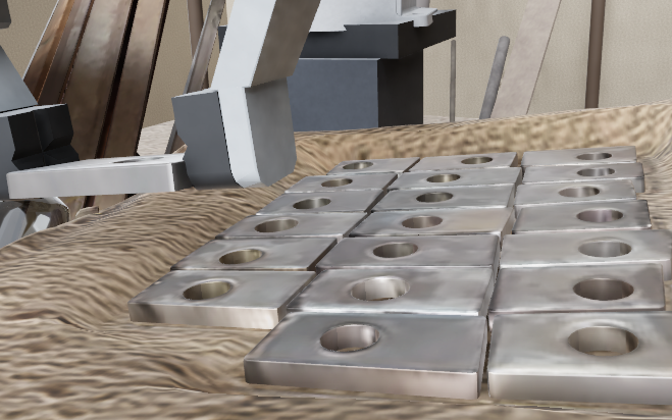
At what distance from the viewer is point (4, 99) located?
15.6 centimetres

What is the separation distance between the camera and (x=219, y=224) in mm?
249

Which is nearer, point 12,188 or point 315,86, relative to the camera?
point 12,188

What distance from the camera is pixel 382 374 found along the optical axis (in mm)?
133

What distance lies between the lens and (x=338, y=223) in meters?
0.223

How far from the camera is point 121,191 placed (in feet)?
0.441

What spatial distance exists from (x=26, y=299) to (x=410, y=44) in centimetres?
52.1

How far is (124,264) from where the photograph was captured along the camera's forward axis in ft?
0.685

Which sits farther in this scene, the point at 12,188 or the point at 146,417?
the point at 12,188

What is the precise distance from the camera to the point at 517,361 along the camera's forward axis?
0.424ft

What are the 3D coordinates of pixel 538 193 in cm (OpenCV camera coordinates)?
(6.1, -0.5, 22.8)

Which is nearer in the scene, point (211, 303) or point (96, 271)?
point (211, 303)

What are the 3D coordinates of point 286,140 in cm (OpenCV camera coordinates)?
(-0.9, -1.3, 14.0)

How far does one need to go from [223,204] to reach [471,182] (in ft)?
0.279

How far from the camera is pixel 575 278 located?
161mm

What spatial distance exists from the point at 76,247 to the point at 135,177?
0.096m

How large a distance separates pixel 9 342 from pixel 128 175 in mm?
54
